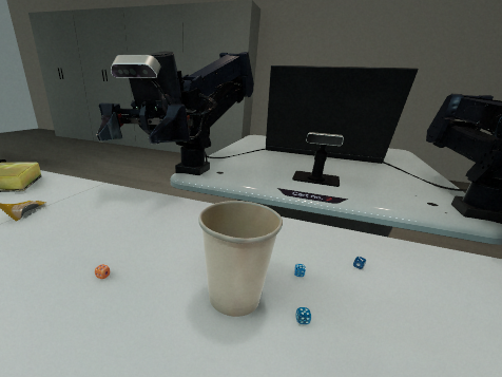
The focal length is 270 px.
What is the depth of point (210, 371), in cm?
21.0
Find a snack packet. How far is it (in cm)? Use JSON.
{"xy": [12, 212], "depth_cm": 41.2}
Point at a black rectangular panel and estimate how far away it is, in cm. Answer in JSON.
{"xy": [381, 94], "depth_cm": 74.6}
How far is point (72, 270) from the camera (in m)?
0.313
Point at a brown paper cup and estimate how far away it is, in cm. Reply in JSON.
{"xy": [239, 234], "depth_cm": 28.7}
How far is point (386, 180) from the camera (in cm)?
69.9
